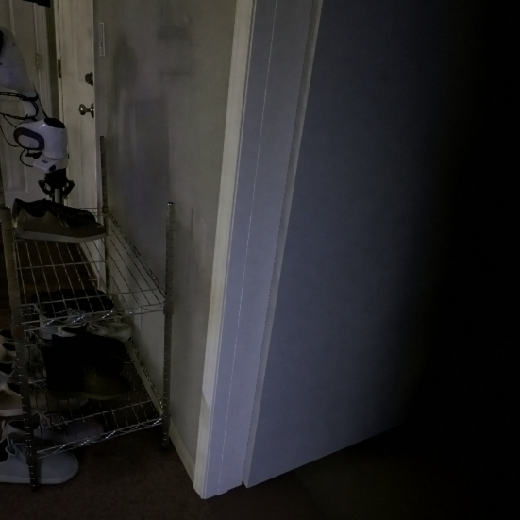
Report the depth value at the shoe seen at (36, 221). Use a full sentence.
The estimated depth of the shoe seen at (36, 221) from the camera is 1.57 m.
How much jaw opening does the shoe seen at (36, 221) require? Use a full sentence.
Measured across, the shoe seen at (36, 221) comes to 0.11 m.
